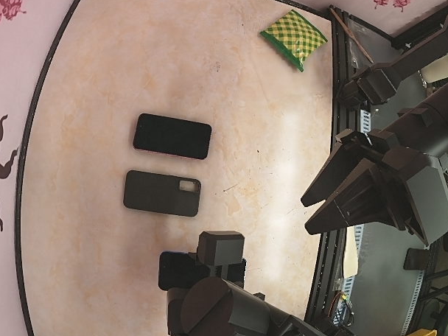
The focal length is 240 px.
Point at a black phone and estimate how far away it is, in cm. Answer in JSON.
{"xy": [194, 147], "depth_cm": 44.1}
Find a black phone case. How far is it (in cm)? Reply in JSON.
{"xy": [169, 202], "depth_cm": 43.9}
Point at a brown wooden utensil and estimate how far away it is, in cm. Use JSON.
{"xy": [368, 57], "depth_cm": 59.4}
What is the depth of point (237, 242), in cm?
29.8
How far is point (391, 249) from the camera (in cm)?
59.5
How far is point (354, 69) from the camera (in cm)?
59.4
